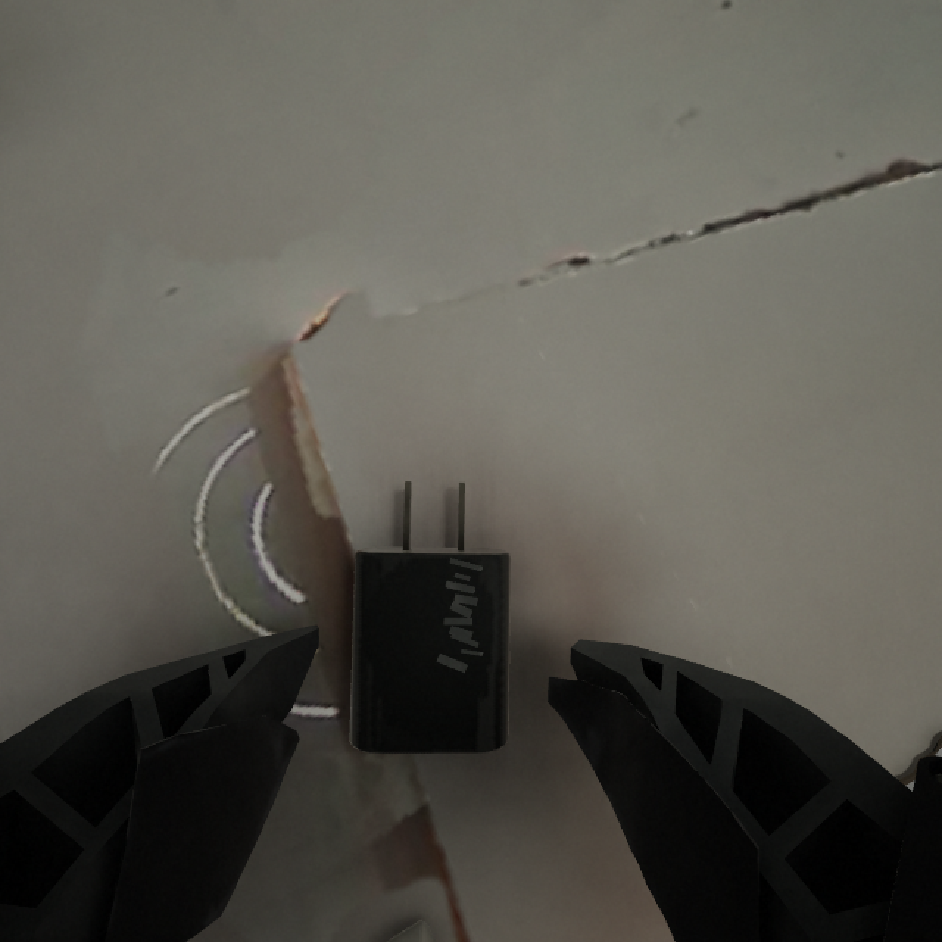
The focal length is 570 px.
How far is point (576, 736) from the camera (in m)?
0.101
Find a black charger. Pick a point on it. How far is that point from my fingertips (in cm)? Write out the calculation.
Where the fingertips would meet: pixel (441, 672), depth ≈ 11.6 cm
Black charger: pixel (448, 642), depth ≈ 12.3 cm
Forward = object depth - fingertip depth = 12.3 - 11.6 = 0.7 cm
Right of the fingertips ≈ 0.1 cm
Down from the fingertips ≈ -0.4 cm
Total distance = √(forward² + right² + down²) = √(0.7² + 0.1² + (-0.4)²) = 0.8 cm
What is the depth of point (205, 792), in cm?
6.8
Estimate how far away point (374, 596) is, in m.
0.123
